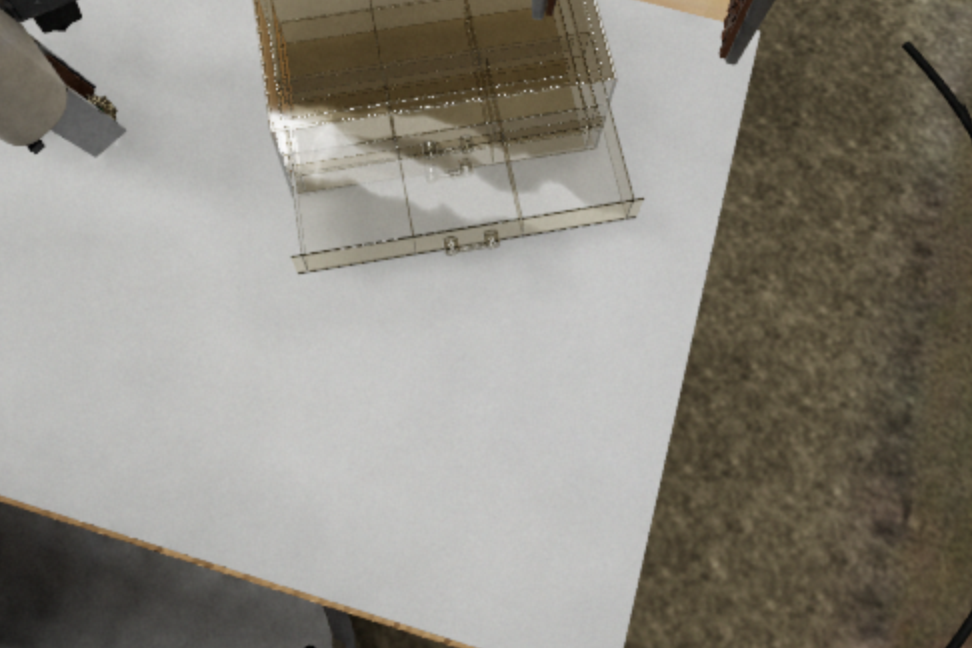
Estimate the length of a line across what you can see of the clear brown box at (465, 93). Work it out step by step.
True size ≈ 23.1 cm
Edge pixels: (268, 121), (615, 72)
Apparent size = √((615 − 268)² + (121 − 72)²) = 350 px
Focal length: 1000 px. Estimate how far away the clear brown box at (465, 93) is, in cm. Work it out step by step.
Distance from the camera = focal length × true size ÷ apparent size = 1000 × 23.1 ÷ 350 = 66.0 cm
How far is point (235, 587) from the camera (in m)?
0.845
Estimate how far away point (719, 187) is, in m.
0.742
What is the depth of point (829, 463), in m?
1.248
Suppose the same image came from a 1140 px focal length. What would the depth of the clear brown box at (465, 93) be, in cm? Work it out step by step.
Distance from the camera = focal length × true size ÷ apparent size = 1140 × 23.1 ÷ 350 = 75.2 cm
